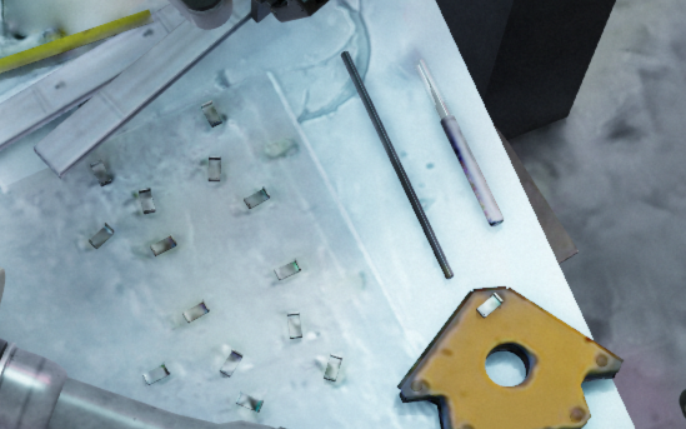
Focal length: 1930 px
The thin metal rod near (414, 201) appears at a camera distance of 1.3 metres.
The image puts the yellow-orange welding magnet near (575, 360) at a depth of 1.2 metres.
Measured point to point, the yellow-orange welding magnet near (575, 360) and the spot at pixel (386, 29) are 0.3 metres apart.
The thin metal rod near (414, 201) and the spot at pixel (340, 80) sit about 0.1 metres from each other.
